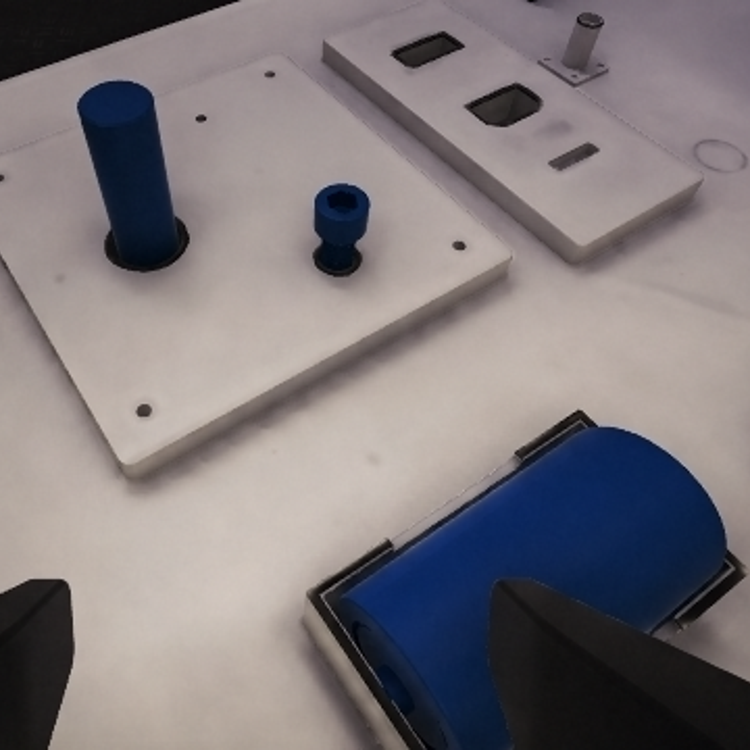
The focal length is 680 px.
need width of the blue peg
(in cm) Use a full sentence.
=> A gripper closing on the blue peg needs an opening of about 1.6 cm.
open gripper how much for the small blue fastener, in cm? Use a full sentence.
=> The small blue fastener is approximately 1.2 cm in width.
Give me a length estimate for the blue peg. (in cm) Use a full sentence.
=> Measured end to end, the blue peg is approximately 4.4 cm.
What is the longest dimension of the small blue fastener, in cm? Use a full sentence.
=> Measured along its longest side, the small blue fastener is about 2.1 cm.
